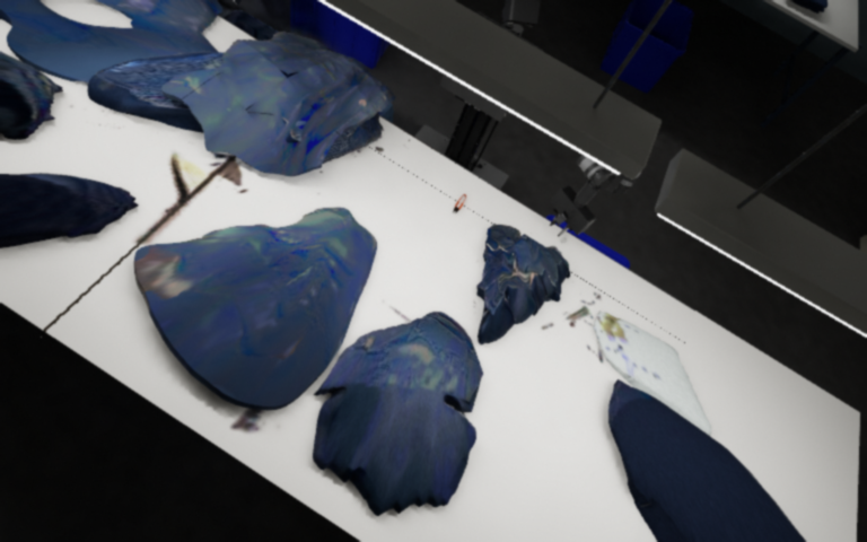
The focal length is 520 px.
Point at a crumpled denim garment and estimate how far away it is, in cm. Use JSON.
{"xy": [524, 267], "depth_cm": 178.1}
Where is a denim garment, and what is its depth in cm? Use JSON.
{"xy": [385, 460], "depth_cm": 139.7}
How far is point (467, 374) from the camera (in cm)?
158.9
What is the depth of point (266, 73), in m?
1.77
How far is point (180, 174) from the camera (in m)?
1.72
